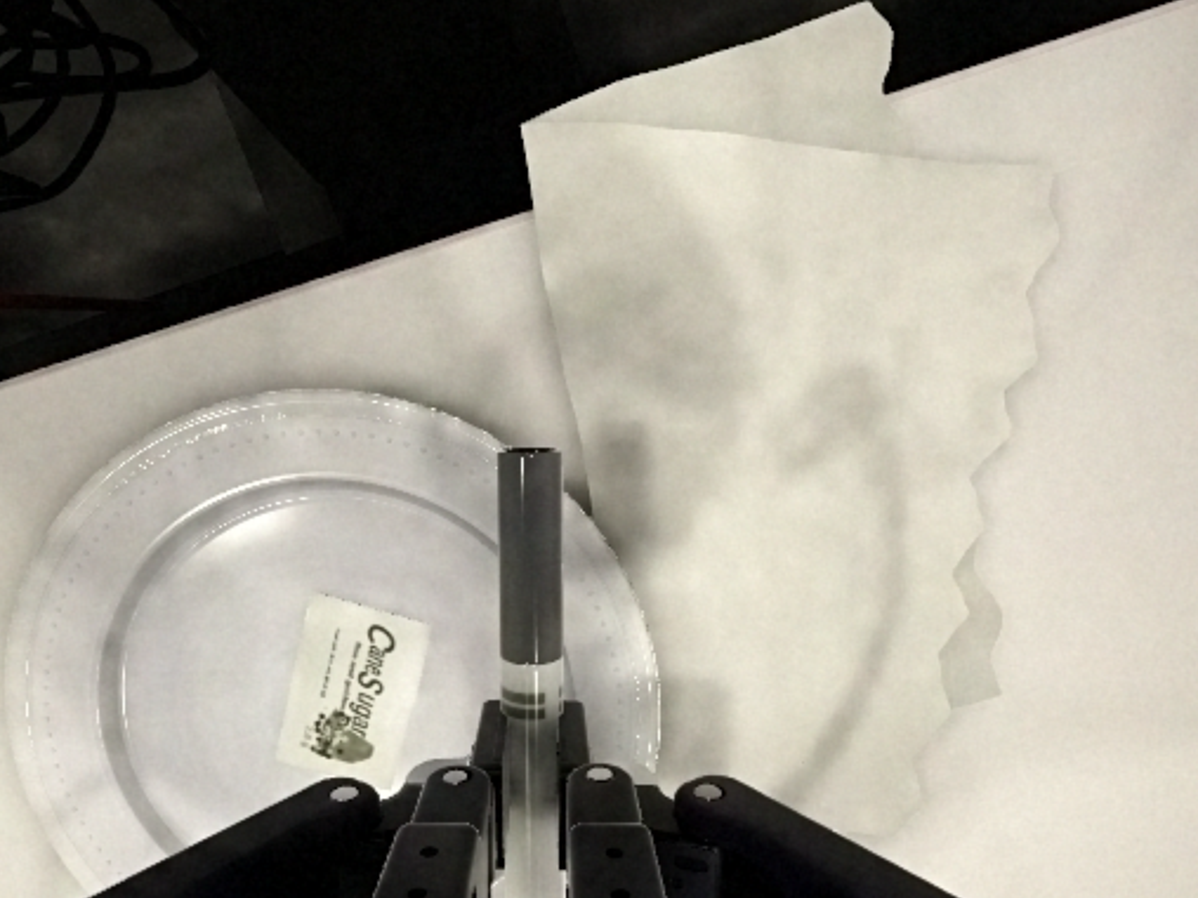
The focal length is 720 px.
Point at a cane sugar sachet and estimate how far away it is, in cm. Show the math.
Position in the image: (359, 644)
Edges: (292, 675), (412, 707)
Size in pixels = √((412 - 292)² + (707 - 675)²) = 124 px
True size ≈ 3.7 cm
Distance = focal length × true size / size in pixels = 720 × 3.7 / 124 = 21.5 cm
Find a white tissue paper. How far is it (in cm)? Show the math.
Position in the image: (760, 314)
Edges: (760, 40), (919, 805)
Size in pixels = √((919 - 760)² + (805 - 40)²) = 781 px
True size ≈ 22.3 cm
Distance = focal length × true size / size in pixels = 720 × 22.3 / 781 = 20.6 cm
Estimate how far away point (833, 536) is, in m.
0.208
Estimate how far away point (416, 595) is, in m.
0.213
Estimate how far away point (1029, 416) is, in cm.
20.7
